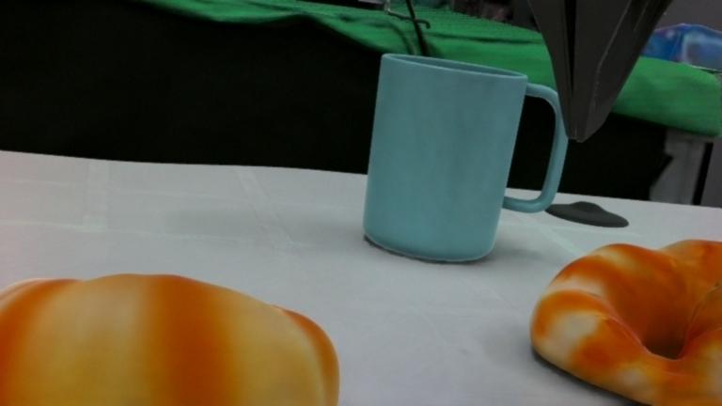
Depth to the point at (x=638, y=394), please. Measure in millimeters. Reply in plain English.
350mm from the camera.
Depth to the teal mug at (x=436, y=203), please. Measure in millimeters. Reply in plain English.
502mm from the camera.
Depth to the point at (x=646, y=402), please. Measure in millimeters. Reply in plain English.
352mm from the camera.
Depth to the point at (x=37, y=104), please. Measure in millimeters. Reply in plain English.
855mm from the camera.
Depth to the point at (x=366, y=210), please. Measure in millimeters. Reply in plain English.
531mm from the camera.
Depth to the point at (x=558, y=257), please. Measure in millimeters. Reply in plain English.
560mm from the camera.
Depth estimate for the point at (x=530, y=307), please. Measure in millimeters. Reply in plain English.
About 456mm from the camera.
